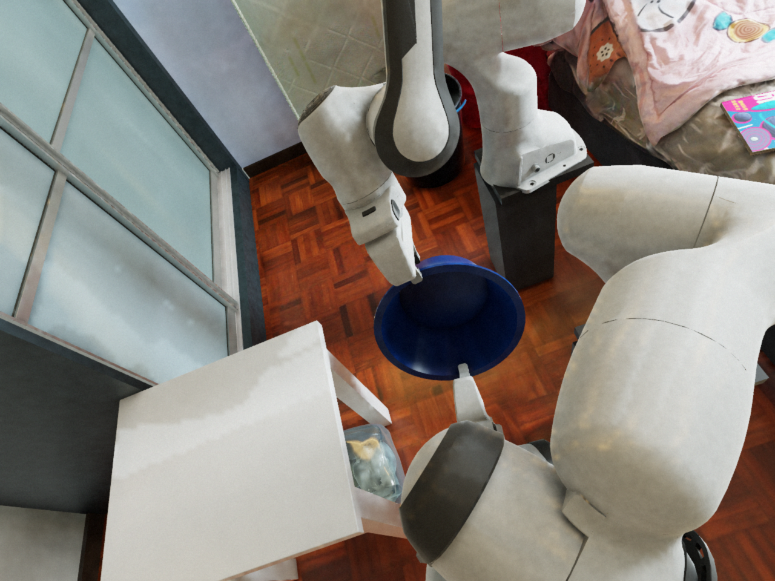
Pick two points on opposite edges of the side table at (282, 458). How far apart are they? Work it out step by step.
Physical size ≈ 65.2 cm
Edge pixels: (106, 524), (390, 418)
Size in pixels = √((390 - 106)² + (524 - 418)²) = 303 px
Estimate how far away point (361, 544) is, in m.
1.063
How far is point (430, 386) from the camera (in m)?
1.216
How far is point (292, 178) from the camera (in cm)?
187.1
